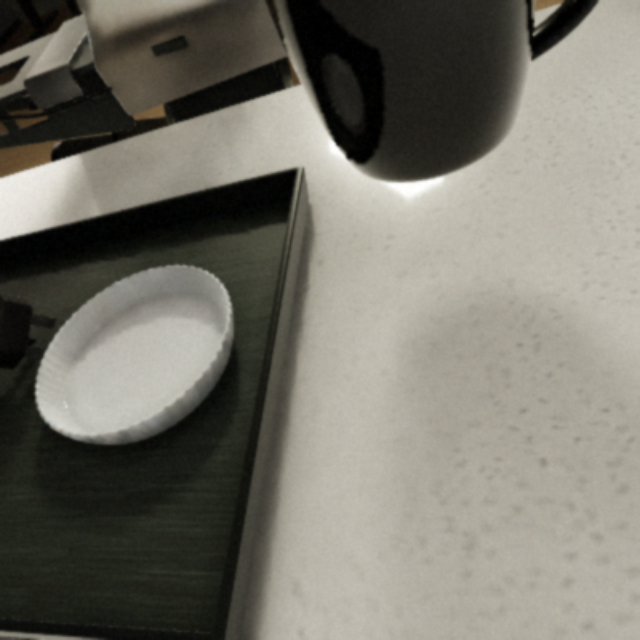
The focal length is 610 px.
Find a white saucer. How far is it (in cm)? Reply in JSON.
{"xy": [120, 384], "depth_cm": 28.7}
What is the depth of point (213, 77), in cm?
59.7
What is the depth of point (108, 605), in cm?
21.6
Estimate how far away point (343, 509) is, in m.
0.211
